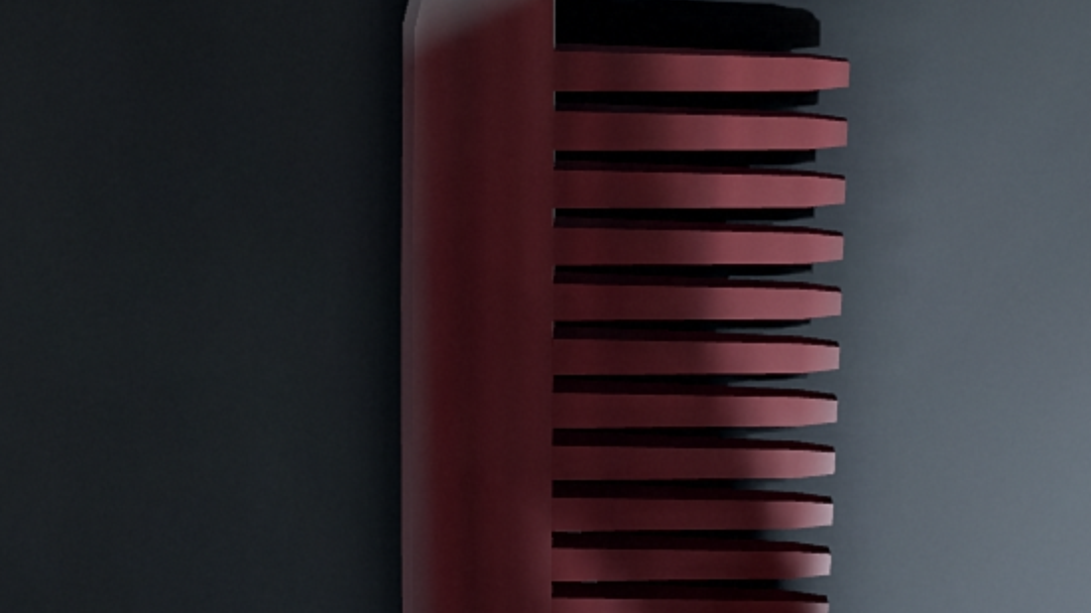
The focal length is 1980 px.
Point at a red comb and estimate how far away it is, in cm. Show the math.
Pixel: (516, 572)
Edge pixels: (403, 450), (834, 462)
Apparent size = √((834 − 403)² + (462 − 450)²) = 431 px
Physical size ≈ 2.3 cm
Distance from the camera = focal length × physical size / apparent size = 1980 × 2.3 / 431 = 10.6 cm
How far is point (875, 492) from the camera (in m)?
0.111
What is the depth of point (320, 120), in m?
0.103
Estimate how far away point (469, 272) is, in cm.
10.2
